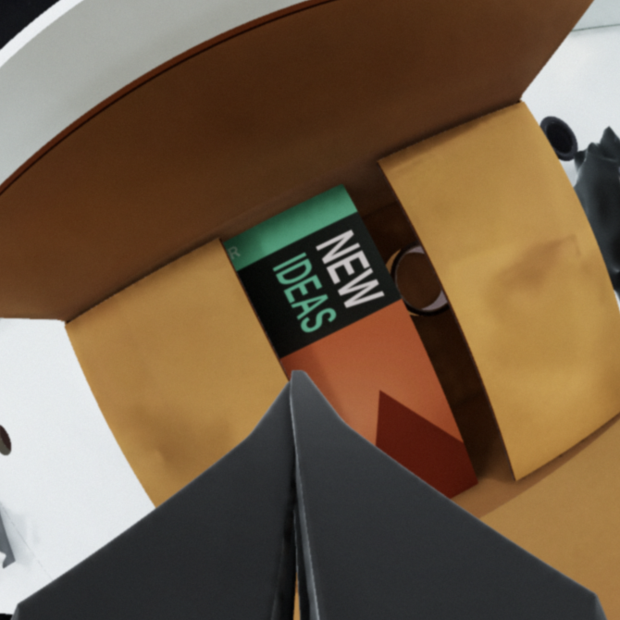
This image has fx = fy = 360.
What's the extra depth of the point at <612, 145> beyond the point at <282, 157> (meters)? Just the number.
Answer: 0.146
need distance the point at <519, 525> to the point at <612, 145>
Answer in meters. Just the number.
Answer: 0.458
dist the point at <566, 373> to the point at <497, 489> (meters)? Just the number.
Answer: 0.107
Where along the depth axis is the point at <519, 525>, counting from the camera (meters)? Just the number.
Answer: 0.203
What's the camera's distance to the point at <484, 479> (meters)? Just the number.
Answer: 0.264
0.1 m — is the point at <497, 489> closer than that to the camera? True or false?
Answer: False.
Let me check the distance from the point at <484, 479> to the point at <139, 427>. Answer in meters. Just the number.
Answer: 0.282
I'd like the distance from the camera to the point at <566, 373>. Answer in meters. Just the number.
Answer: 0.226
